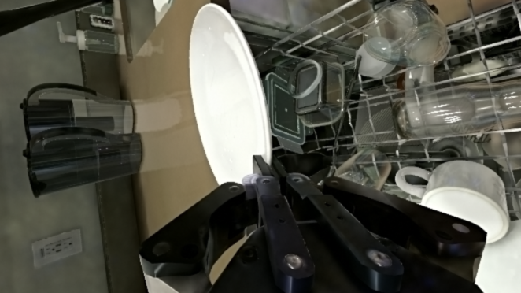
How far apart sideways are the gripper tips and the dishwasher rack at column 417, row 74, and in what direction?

Right: 34.9 cm.

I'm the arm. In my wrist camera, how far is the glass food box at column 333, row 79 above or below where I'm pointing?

Up: 4.3 cm.

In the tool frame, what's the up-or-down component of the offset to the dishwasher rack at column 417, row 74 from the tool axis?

Up: 5.5 cm.

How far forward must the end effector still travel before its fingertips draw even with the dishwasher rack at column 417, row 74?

26.9 cm.

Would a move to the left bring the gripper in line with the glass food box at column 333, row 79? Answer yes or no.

No.

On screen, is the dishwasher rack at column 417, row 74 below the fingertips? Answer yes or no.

No.

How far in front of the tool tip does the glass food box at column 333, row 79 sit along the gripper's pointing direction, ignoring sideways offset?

32.3 cm.

